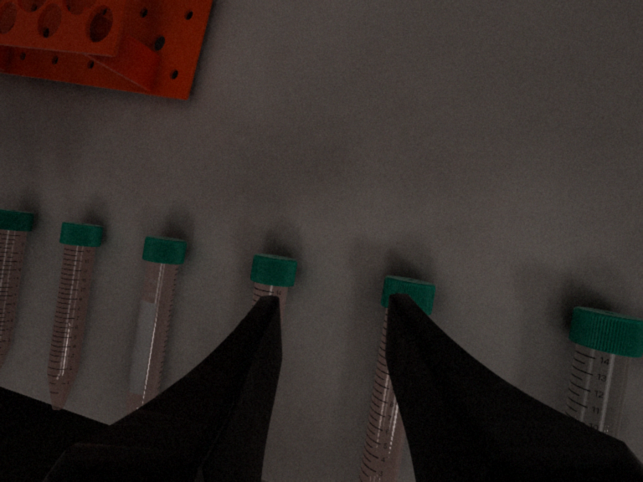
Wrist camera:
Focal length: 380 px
Q: is the spot at pixel (x=62, y=211) closer than 0.12 metres to the camera
Write 1 for yes and 0 for no.
A: 0
Q: nearer the camera? the spot at pixel (x=571, y=182) or the spot at pixel (x=216, y=176)
A: spot at pixel (x=571, y=182)
Q: Give the range difference of the spot at pixel (x=90, y=142) relative to the spot at pixel (x=198, y=56). [meters] Roughly is fine.
A: 0.04
Q: Distance of the test tube at (x=162, y=276) from the lens (meters)? Roughly is fine.
A: 0.21
Q: Could you estimate how far the spot at pixel (x=458, y=27) is from the camera (meters)? Roughly is fine.
A: 0.18
Q: For this image, determine the depth of the spot at pixel (x=511, y=346). [meters] Roughly is fine.
A: 0.16
Q: How distant is the spot at pixel (x=90, y=142) from the test tube at (x=162, y=276) (meters)? Roughly is fine.
A: 0.12
